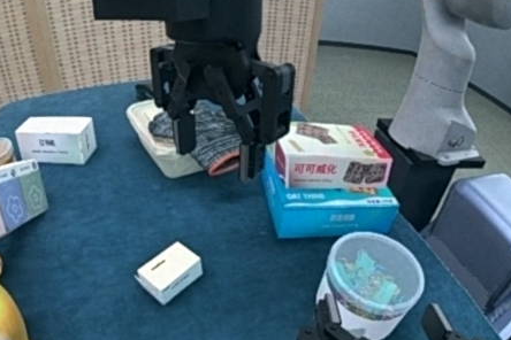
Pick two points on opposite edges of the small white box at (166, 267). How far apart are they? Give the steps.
Physical size ~ 4.4 cm
Opposite edges: (157, 256), (183, 288)
Size in pixels = sqrt((183 - 157)**2 + (288 - 256)**2) = 41 px
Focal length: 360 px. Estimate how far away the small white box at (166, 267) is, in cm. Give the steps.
Distance from the camera = focal length * physical size / size in pixels = 360 * 4.4 / 41 = 38.6 cm
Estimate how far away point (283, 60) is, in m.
1.296
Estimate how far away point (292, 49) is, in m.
1.274
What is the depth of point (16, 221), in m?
0.378
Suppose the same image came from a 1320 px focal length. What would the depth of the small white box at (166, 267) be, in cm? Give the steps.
Distance from the camera = focal length * physical size / size in pixels = 1320 * 4.4 / 41 = 141.7 cm
